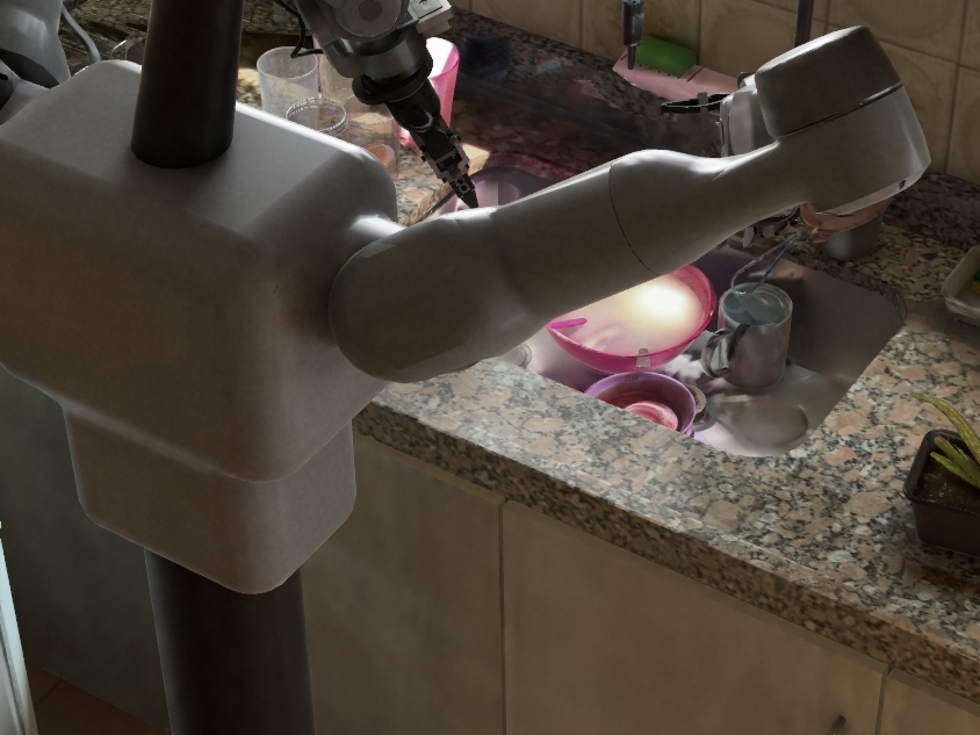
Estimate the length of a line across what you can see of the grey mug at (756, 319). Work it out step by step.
Actual size ≈ 11.5 cm
Opposite edges: (735, 385), (769, 283)
Apparent size = sqrt((769 - 735)^2 + (385 - 283)^2) = 108 px
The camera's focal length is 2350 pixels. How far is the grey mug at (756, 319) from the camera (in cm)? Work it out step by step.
Distance = focal length * actual size / apparent size = 2350 * 11.5 / 108 = 250.2 cm
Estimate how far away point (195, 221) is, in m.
1.680
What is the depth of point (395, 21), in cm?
221.0
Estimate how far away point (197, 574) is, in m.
1.939
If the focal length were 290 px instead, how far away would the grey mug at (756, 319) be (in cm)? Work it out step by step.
Distance = focal length * actual size / apparent size = 290 * 11.5 / 108 = 30.9 cm
